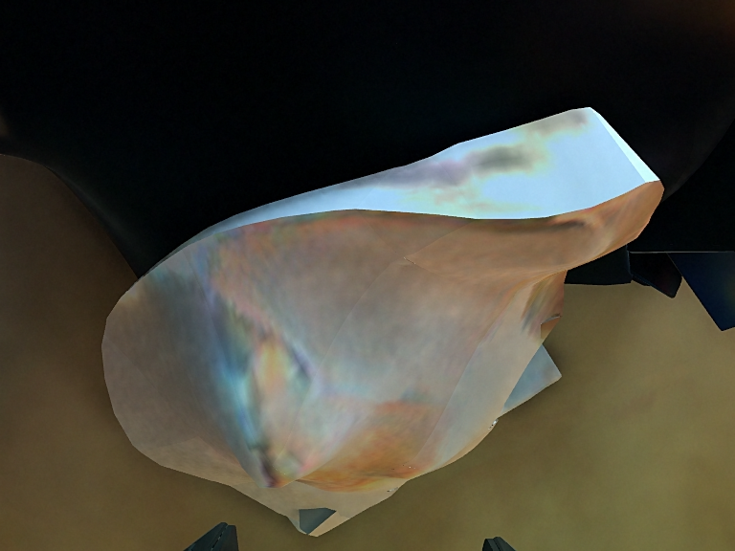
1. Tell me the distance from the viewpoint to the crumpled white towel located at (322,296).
I'd say 0.241 m.
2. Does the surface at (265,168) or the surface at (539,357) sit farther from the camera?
The surface at (539,357) is more distant.
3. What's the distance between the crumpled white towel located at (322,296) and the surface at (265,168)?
I get 0.046 m.
